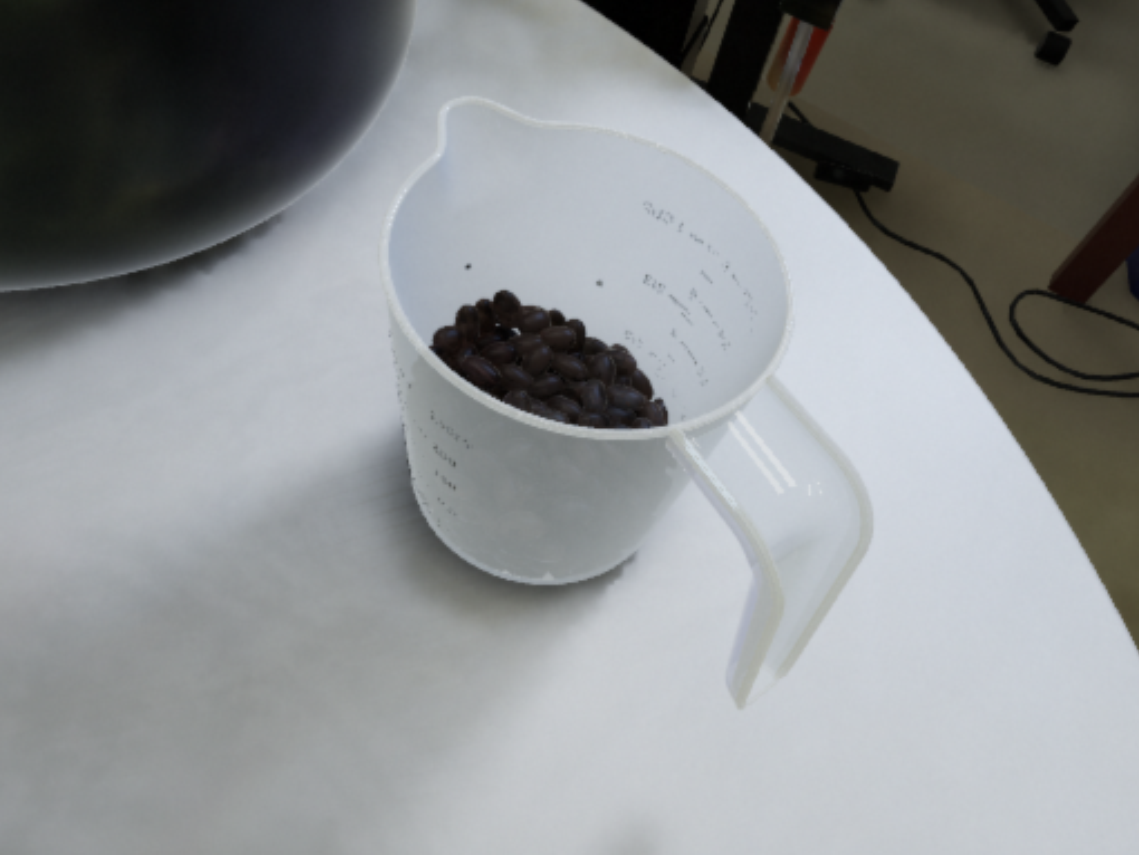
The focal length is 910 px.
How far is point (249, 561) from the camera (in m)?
0.215
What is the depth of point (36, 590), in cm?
20.1
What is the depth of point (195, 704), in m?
0.195
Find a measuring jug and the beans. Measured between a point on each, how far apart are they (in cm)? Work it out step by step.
Measuring jug: pixel (688, 320), depth ≈ 22.9 cm
Beans: pixel (539, 373), depth ≈ 22.9 cm
Offset in the image plane ≈ 4.0 cm
Depth offset = 22.9 − 22.9 = 0.0 cm
Straight-line distance = √(offset in the image plane² + depth offset²) = √(4.0² + 0.0²) = 4.0 cm
